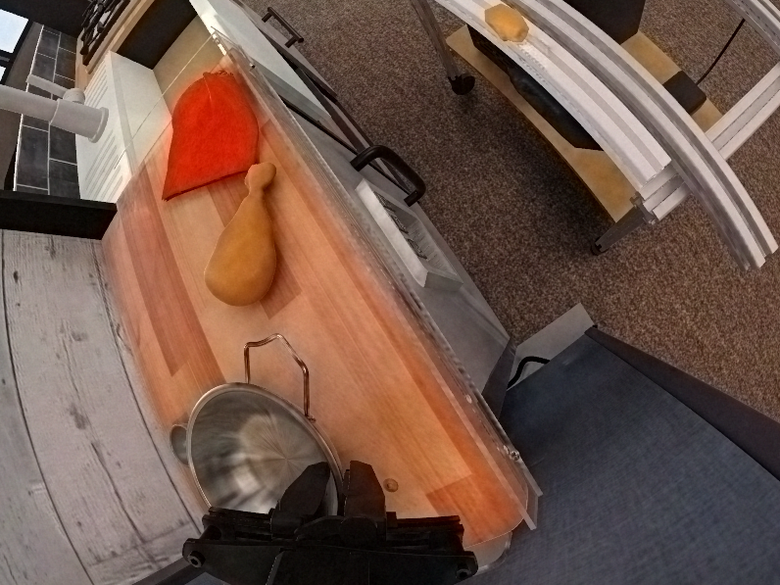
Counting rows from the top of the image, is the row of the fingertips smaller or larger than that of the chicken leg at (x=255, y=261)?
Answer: Larger.
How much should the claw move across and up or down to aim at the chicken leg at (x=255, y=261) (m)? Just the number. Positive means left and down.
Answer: 0.049, -0.109
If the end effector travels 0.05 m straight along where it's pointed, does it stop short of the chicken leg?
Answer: No.
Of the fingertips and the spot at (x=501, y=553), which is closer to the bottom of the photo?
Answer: The spot at (x=501, y=553).
